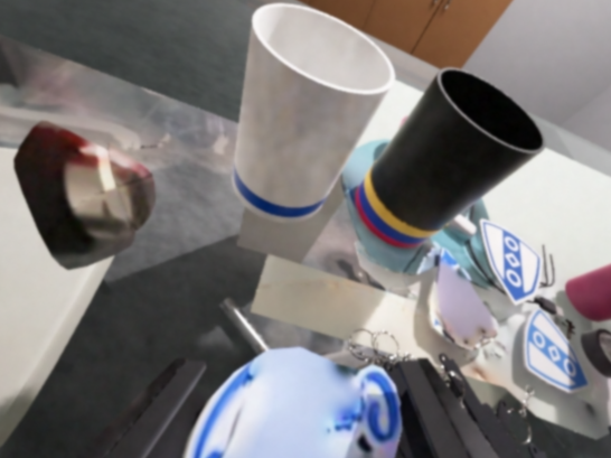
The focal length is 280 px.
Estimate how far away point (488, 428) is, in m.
0.218
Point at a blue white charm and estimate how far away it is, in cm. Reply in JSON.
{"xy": [288, 456], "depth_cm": 9.3}
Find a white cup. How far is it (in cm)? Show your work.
Position in the image: (310, 57)
Edges: (301, 220), (327, 14)
Span in pixels = √((327 - 301)² + (220 - 14)²) = 208 px
Actual span ≈ 17.5 cm
Distance from the camera = focal length · actual span / span in pixels = 280 · 17.5 / 208 = 23.6 cm
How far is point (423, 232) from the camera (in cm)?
28.2
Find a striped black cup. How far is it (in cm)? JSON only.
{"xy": [450, 160], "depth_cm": 21.4}
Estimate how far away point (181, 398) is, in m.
0.091
